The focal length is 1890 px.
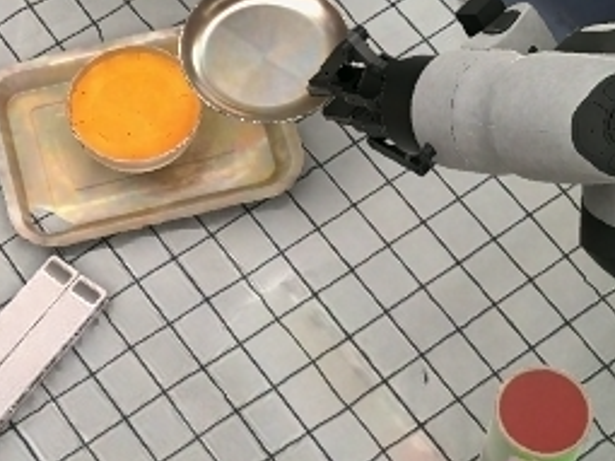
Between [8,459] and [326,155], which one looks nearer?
[8,459]

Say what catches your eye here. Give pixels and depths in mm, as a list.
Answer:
- metal plate [247,47]: 1533 mm

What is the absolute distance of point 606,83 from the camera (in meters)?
1.212

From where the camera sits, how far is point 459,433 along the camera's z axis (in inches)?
60.30

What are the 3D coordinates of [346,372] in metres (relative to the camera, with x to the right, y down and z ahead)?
(0.031, 0.116, 1.554)

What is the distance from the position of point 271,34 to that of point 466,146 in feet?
0.961

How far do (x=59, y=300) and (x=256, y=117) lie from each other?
22.8 cm

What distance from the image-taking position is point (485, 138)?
1.281 metres

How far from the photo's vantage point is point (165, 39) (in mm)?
1671

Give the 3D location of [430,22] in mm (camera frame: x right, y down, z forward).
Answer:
(111, -187, 1703)

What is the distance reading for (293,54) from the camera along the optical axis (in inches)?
60.25

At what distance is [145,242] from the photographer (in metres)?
1.596

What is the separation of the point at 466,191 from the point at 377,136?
201 millimetres

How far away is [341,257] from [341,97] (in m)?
0.157

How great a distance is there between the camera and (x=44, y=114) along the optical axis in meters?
1.649

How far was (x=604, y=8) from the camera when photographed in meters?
1.818
